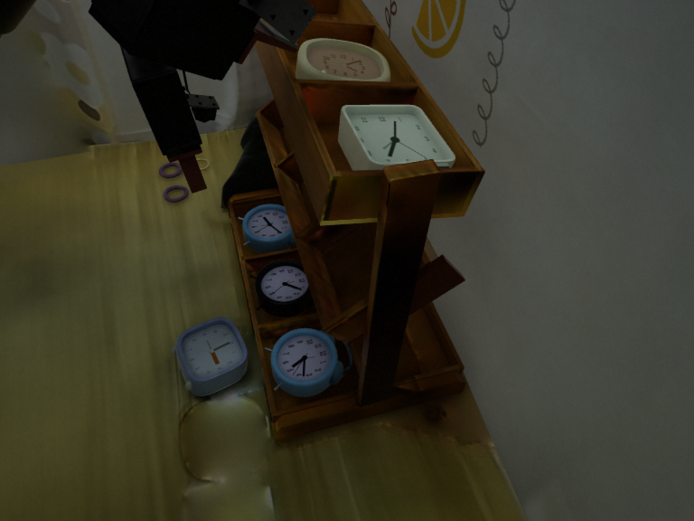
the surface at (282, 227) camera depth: 82.9 cm
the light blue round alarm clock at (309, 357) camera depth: 67.4 cm
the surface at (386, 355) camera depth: 54.6 cm
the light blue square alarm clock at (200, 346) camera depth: 68.8 cm
